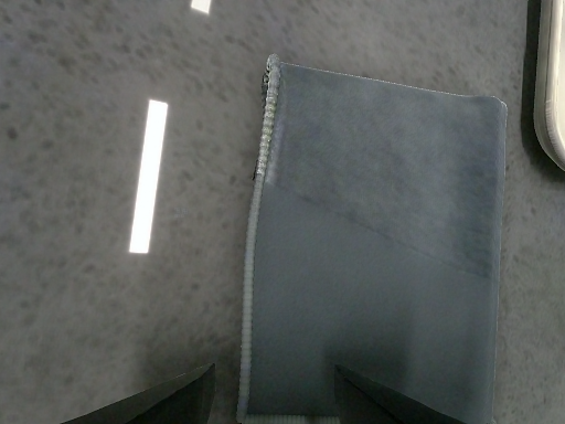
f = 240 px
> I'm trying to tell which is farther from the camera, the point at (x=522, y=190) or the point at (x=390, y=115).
point at (x=522, y=190)
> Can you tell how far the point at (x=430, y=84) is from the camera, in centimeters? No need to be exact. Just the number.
13
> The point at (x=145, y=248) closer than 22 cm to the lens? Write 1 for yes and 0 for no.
1
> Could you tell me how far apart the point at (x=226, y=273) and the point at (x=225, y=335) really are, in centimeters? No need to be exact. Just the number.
3
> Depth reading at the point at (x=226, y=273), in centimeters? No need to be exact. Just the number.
10
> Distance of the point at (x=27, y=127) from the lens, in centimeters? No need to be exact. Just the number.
9
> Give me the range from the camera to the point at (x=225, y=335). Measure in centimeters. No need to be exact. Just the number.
10
